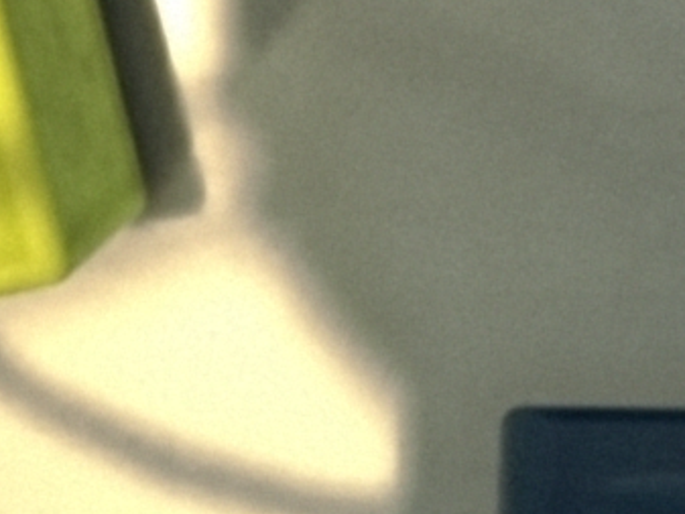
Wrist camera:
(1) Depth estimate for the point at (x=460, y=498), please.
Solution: 26.1 centimetres
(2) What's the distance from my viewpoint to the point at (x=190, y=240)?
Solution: 25.7 centimetres
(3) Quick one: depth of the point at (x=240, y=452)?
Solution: 26.2 centimetres
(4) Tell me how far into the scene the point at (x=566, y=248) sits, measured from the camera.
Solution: 25.3 centimetres
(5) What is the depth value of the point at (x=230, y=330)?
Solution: 25.9 centimetres
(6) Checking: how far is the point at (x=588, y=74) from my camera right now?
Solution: 24.8 centimetres
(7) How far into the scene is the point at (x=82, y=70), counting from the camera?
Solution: 23.3 centimetres
